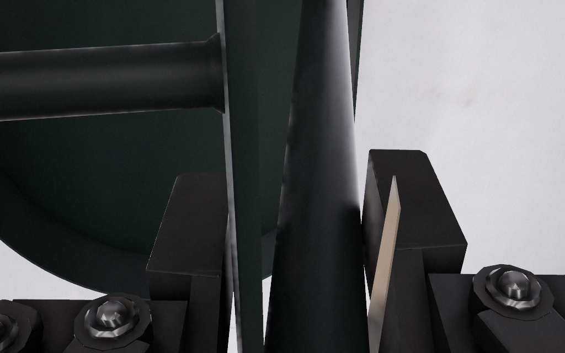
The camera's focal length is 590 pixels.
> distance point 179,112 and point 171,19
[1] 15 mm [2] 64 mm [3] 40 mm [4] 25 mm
3
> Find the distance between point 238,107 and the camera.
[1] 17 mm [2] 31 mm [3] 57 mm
2
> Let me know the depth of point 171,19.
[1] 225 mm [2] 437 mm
1
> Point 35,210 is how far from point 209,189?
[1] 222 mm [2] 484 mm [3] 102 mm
1
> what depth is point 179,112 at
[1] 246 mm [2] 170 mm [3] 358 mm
1
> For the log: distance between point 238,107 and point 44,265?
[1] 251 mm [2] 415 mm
1
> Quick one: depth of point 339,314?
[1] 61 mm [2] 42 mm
1
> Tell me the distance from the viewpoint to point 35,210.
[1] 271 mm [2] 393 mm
1
